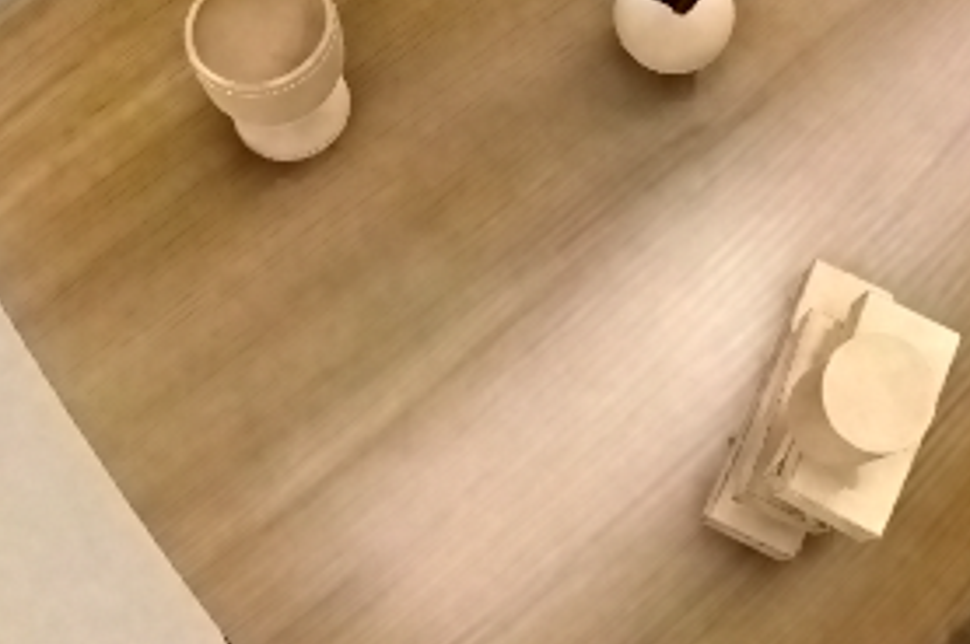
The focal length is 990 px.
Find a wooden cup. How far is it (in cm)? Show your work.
Location: (278, 96)
Opposite edges: (208, 94), (339, 29)
Span in pixels = sqrt((339 - 208)^2 + (94 - 29)^2) = 146 px
True span: about 4.4 cm
Depth = focal length * true span / span in pixels = 990 * 4.4 / 146 = 29.8 cm
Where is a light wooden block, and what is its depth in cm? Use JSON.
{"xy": [838, 495], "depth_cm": 23.0}
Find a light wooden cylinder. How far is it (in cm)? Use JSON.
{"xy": [849, 425], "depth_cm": 20.8}
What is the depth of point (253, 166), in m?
0.333
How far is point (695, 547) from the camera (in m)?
0.281
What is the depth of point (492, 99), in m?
0.339
